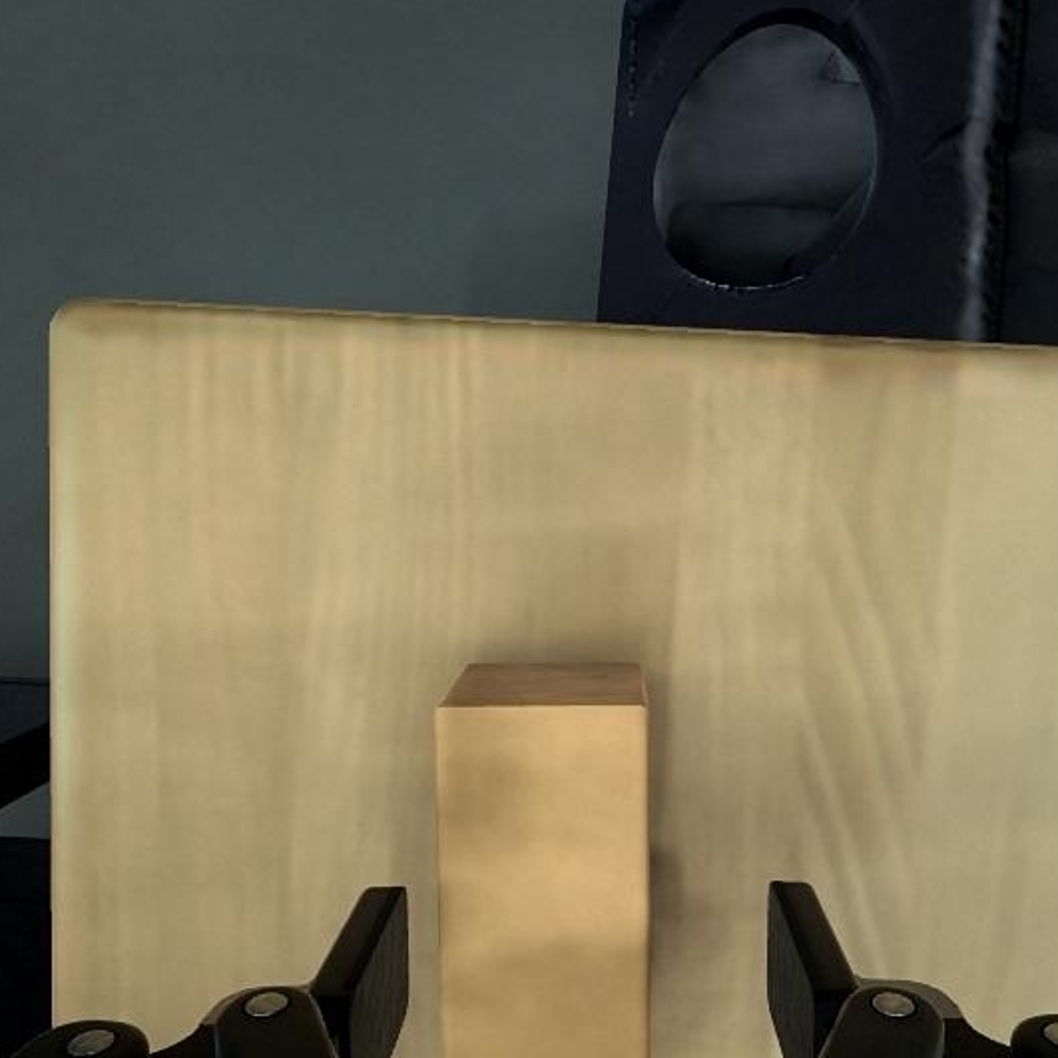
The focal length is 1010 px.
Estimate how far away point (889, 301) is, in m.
0.68
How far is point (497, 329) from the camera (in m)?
0.20
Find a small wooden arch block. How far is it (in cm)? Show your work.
Location: (523, 1005)
Endpoints: (438, 894), (649, 891)
Span in the image = √((649 − 438)² + (894 − 891)²) = 211 px
Actual span ≈ 3.6 cm
Depth = focal length × actual span / span in the image = 1010 × 3.6 / 211 = 17.2 cm
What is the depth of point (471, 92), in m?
1.15
